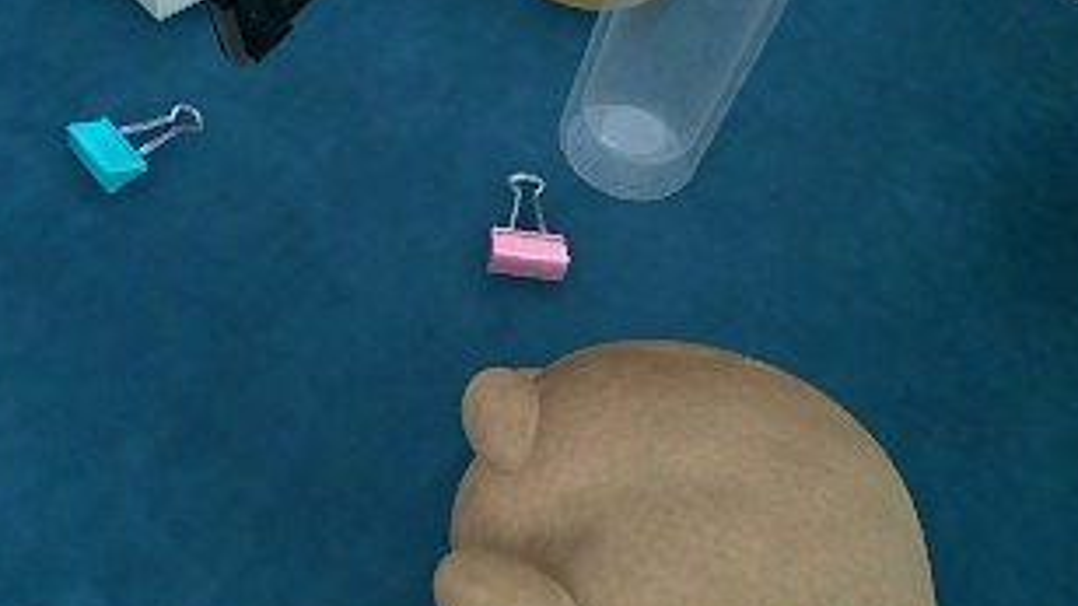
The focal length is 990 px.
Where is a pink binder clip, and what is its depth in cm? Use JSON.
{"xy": [516, 250], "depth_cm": 40.4}
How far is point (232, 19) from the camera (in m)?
0.280
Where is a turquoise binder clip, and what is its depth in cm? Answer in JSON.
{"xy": [106, 162], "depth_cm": 40.1}
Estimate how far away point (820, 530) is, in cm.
22.8
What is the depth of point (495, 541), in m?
0.268
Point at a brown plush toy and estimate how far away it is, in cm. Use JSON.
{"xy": [687, 572], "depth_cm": 22.4}
